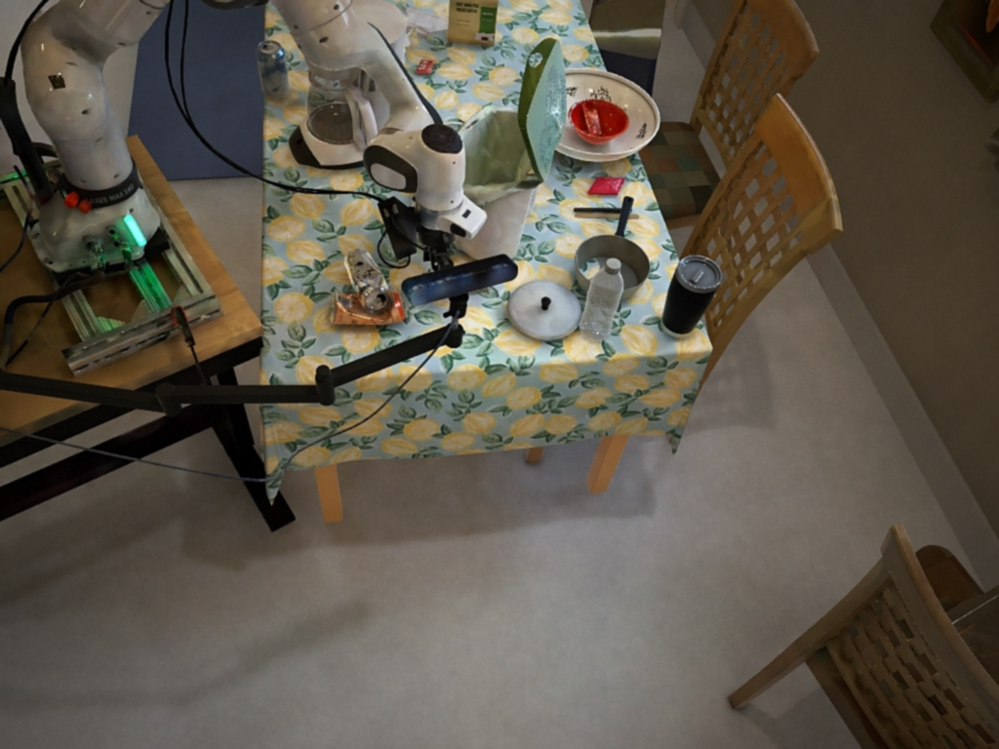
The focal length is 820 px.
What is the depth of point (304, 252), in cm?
171.7
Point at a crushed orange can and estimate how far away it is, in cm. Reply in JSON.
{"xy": [343, 312], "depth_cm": 157.1}
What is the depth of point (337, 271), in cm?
169.4
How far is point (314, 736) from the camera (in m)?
1.872
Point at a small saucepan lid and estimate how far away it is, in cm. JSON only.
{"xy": [526, 312], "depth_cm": 164.8}
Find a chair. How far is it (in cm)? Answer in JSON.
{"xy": [685, 178], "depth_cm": 245.2}
